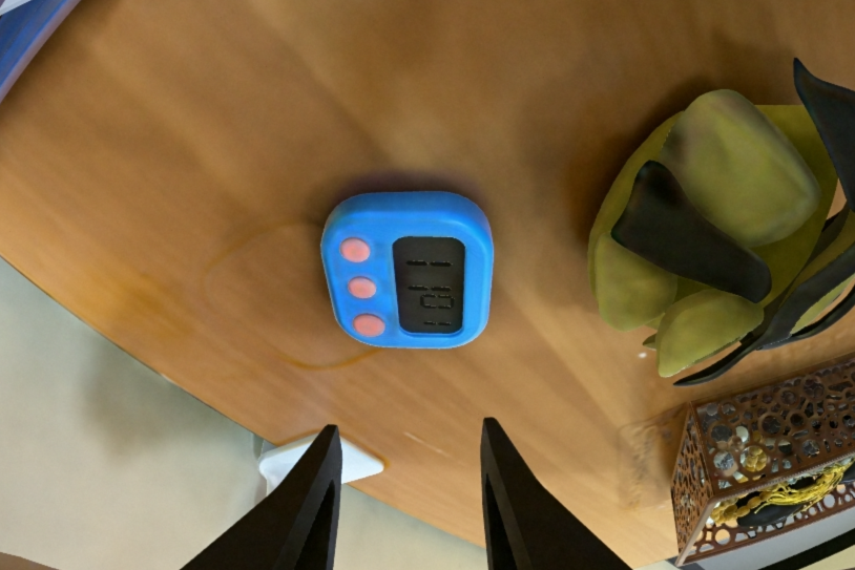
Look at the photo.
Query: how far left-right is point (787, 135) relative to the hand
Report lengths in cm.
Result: About 10.9 cm to the right.
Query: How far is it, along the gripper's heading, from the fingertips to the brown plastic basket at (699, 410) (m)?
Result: Roughly 0.100 m.
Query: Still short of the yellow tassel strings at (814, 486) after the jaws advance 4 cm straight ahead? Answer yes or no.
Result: yes
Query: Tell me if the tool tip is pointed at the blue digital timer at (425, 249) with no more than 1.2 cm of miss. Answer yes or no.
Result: no
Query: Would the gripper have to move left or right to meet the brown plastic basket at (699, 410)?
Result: Going by the photo, right.
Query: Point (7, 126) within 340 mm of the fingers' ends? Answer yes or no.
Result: yes
